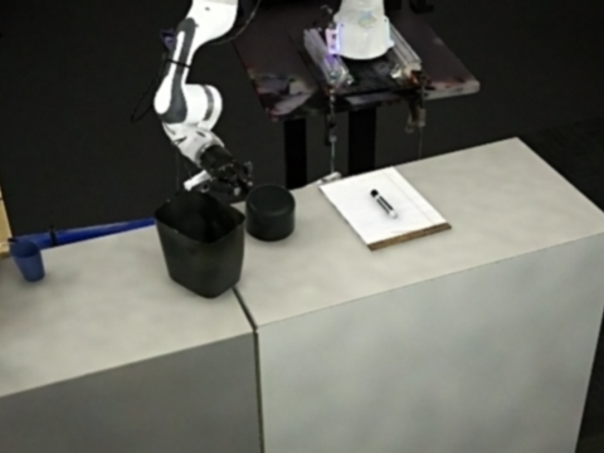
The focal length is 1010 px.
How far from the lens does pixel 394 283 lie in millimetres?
2272

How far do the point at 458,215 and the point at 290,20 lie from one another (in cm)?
101.8

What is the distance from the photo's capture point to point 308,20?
3.171m

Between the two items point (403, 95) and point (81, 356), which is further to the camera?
point (403, 95)

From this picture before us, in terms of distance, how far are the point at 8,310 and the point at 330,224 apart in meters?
0.783

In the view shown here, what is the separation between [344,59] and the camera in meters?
2.914

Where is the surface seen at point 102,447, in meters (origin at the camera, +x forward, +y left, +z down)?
(2.181, 0.433, 0.479)

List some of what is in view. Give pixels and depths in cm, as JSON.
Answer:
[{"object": "white notepad", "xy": [412, 224], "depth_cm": 244.6}, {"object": "black mug", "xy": [267, 208], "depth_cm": 236.2}, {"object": "blue cup", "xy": [32, 269], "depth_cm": 226.8}, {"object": "black trash bin", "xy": [208, 262], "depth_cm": 215.9}]

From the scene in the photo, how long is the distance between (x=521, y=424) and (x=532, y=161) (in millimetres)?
701

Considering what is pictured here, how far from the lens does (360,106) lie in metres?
2.731

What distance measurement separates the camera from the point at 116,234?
244.4cm

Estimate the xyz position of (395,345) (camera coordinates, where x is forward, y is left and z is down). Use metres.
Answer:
(2.362, -0.218, 0.277)

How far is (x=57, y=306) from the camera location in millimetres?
2228

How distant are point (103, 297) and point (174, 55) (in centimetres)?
63.2

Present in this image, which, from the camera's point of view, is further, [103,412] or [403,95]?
[403,95]

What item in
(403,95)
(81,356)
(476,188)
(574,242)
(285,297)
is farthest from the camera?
(403,95)

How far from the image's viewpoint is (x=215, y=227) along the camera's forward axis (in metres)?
2.293

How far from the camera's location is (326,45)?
9.424ft
